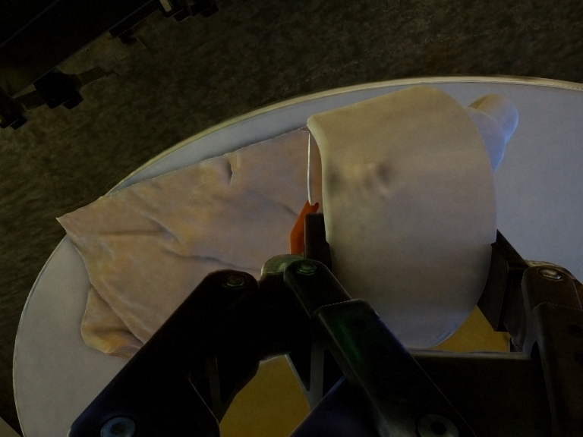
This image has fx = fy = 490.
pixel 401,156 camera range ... 14.1 centimeters.
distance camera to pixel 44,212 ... 150.9 centimeters.
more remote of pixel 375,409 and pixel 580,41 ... Pixel 580,41.
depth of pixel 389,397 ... 7.8 centimeters.
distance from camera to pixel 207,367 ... 9.9 centimeters.
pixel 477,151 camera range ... 14.5 centimeters.
